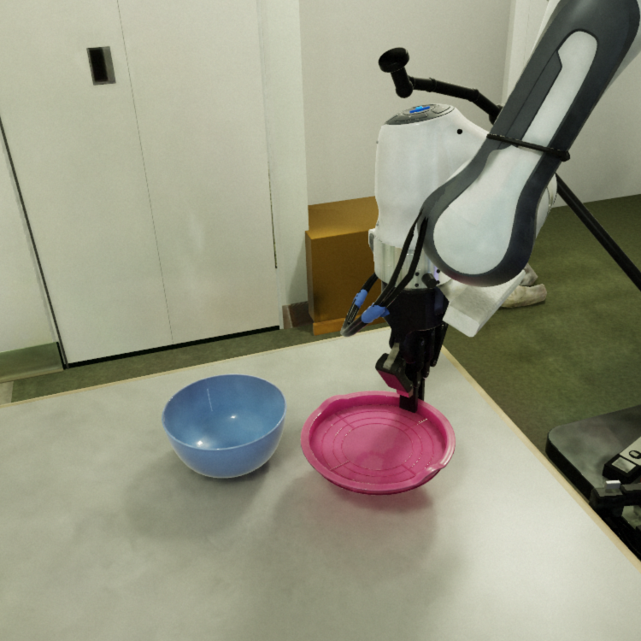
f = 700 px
- I'm trying to tell which is farther from the camera, the pink plate seen at <344, 427> or point <155, 125>.
- point <155, 125>
- I'm trying to tell which is farther from the camera, the blue bowl seen at <230, 438> or point <588, 328>.
- point <588, 328>
- I'm trying to tell which is farther from the camera, point <451, 620> or point <77, 200>.
- point <77, 200>
- I'm trying to tell which is farther from the camera, point <92, 70> or point <196, 405>.
- point <92, 70>
- camera to point <152, 331> distance pls
- 2.48 m
- What is the true 3D distance from point <77, 200> to the blue bowl seen at <230, 438>?
- 1.53 m
- Next, the distance between point <196, 405> and the pink plate seen at <344, 427>.
- 0.20 m
